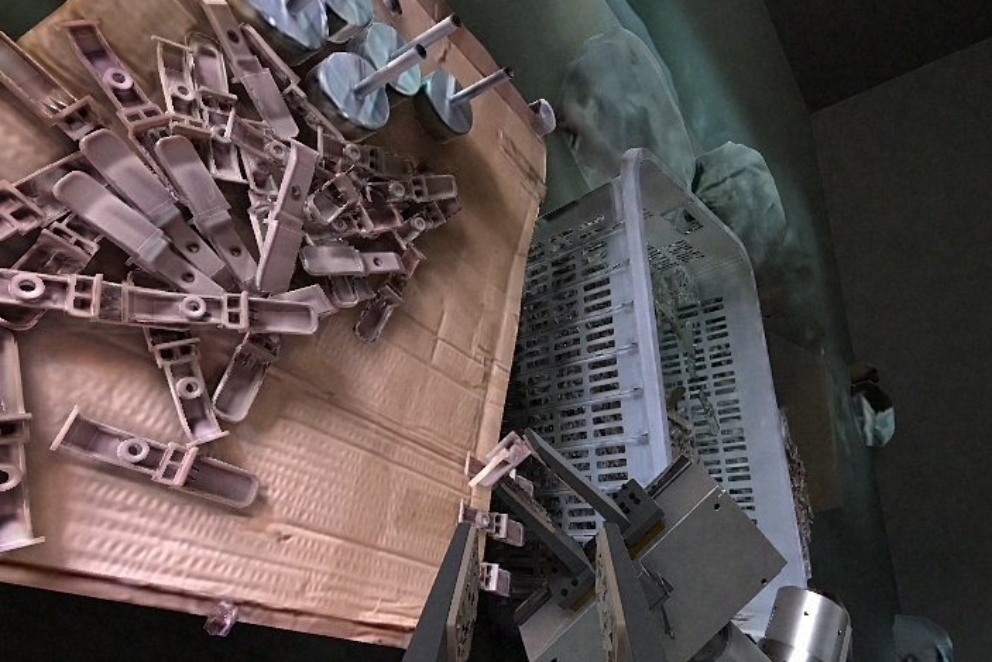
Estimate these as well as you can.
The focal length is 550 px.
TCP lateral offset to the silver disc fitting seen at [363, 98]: 14cm to the left.
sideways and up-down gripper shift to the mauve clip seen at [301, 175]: 15cm to the left, 14cm up.
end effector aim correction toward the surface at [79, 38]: 24cm to the left, 20cm up.
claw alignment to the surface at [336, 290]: 14cm to the left, 7cm up.
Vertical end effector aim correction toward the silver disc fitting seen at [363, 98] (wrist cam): Up.
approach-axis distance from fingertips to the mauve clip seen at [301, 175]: 21cm.
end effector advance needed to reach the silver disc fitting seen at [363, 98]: 30cm.
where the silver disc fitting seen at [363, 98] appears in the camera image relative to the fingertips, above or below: Above.
